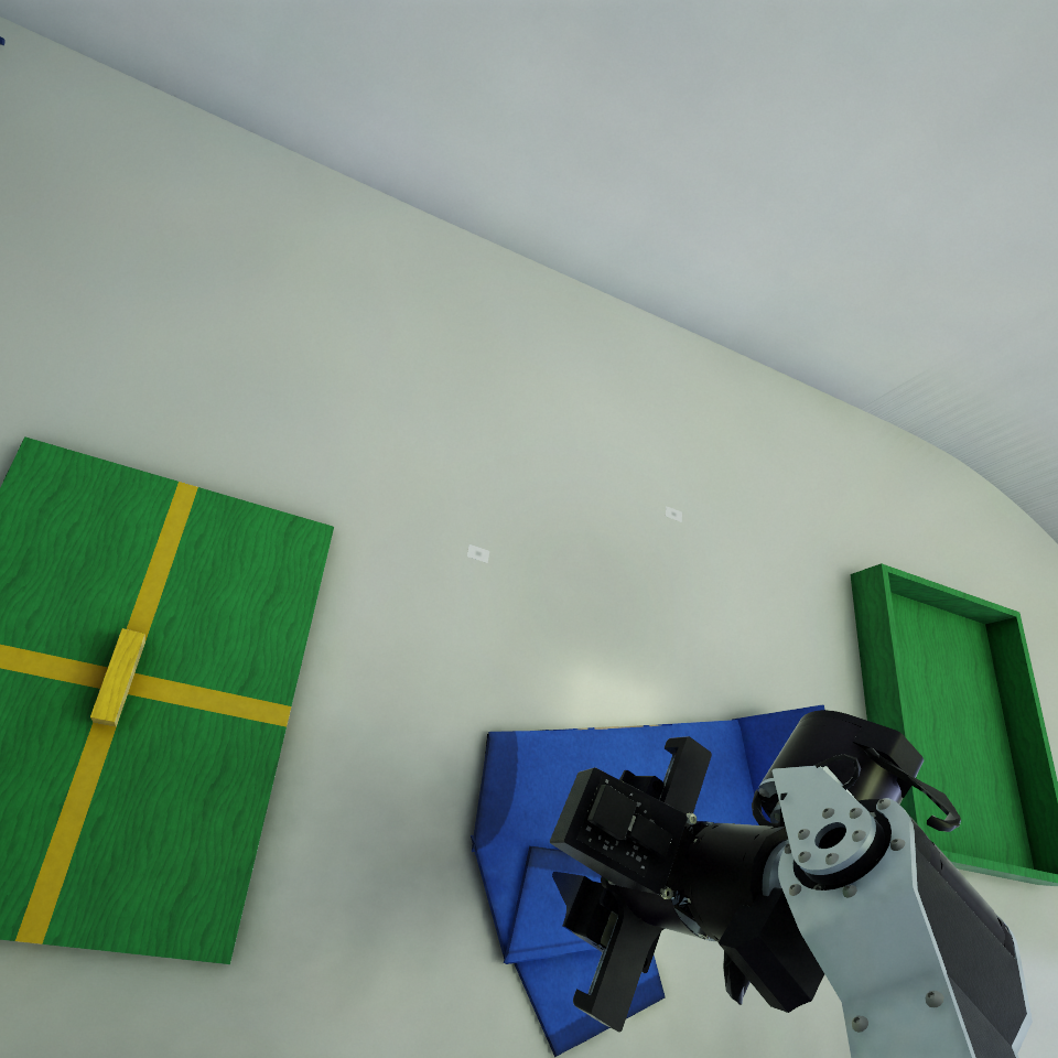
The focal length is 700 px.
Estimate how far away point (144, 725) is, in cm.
45.3
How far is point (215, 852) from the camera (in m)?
0.44
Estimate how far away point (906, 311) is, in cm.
75.5
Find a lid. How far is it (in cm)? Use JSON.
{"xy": [119, 797], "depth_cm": 43.3}
